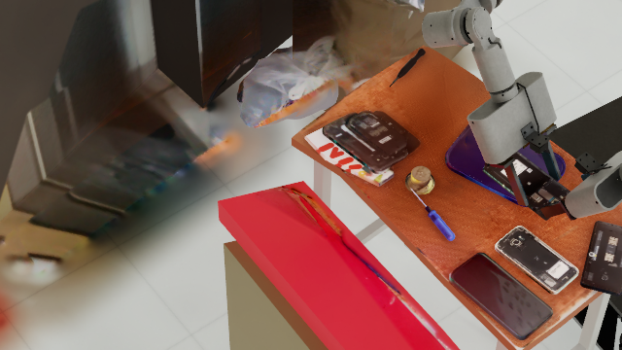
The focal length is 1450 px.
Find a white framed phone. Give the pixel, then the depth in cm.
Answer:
(555, 268), 250.6 cm

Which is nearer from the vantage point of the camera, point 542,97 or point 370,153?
point 542,97

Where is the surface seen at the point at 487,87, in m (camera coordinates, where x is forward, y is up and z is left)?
(2.430, 0.145, -0.295)

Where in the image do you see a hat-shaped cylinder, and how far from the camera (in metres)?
(417, 178), 2.602 metres

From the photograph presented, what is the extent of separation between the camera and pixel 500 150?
2427 millimetres

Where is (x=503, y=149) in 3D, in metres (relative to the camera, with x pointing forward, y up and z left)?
(2.431, 0.043, -0.323)

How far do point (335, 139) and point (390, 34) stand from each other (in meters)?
0.58

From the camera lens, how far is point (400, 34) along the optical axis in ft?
10.60

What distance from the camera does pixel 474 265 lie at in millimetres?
2506

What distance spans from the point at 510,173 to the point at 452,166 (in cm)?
19.3

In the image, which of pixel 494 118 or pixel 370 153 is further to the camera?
pixel 370 153

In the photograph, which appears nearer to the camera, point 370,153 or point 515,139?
point 515,139

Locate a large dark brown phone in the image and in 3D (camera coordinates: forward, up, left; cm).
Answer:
(348, 135), at (267.9, 7.3, -6.9)

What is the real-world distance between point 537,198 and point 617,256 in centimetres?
17.2

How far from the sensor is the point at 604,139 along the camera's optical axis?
3.07m

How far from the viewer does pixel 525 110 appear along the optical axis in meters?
2.45

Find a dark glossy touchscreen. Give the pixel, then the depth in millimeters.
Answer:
[496,287], 2478 millimeters

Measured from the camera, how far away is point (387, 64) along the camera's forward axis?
3.26 meters

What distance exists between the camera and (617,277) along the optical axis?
249.5 cm

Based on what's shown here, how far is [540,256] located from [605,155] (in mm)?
589

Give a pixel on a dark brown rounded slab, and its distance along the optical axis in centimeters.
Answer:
(381, 134), 267.2 centimeters

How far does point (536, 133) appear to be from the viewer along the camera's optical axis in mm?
2456
